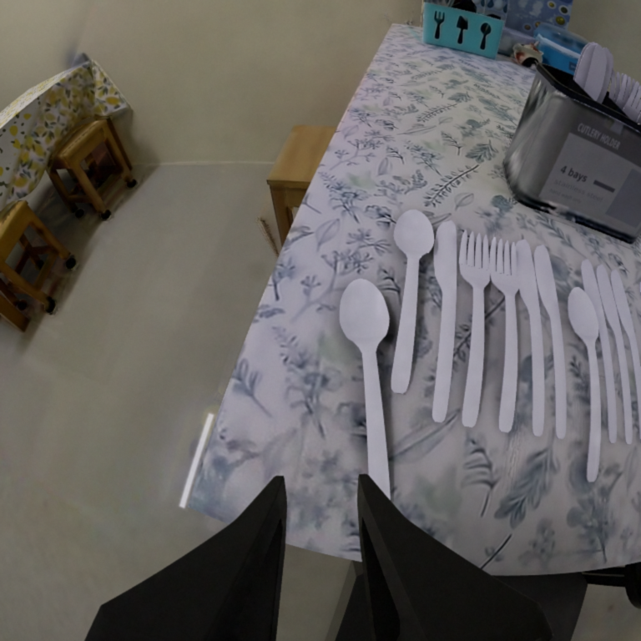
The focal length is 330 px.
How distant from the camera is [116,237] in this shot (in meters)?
1.364

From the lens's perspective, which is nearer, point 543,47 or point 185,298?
point 543,47

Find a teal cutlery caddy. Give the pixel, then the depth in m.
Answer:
(447, 28), 0.517 m

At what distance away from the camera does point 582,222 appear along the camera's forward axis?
259mm

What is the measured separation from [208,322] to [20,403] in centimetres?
96.4

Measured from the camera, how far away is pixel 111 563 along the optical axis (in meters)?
0.701

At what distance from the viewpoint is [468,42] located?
528 mm

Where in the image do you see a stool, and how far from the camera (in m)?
(68, 154), 1.089 m

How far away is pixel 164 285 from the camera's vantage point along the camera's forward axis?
1.199 meters

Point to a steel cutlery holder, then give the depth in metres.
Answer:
(558,129), 0.195 metres

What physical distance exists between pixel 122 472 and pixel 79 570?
1.422 ft

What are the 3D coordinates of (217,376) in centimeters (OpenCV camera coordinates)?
(-32.9, 17.7, 101.1)

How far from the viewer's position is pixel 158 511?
801 millimetres

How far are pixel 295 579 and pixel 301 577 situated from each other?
0.060 ft

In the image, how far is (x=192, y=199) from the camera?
1.441m

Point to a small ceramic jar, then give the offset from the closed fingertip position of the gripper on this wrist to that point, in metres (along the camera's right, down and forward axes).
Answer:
(523,55), offset (0.502, -0.712, 0.416)

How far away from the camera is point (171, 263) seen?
1251 millimetres

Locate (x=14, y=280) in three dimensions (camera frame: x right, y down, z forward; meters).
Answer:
(-1.273, -0.168, 0.950)

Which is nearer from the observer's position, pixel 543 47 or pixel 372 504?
pixel 372 504

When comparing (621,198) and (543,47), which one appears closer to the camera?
(621,198)

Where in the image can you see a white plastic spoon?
(364,330)

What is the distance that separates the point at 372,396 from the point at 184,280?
1179 millimetres

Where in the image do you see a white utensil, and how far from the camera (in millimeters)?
(595, 88), 186 millimeters
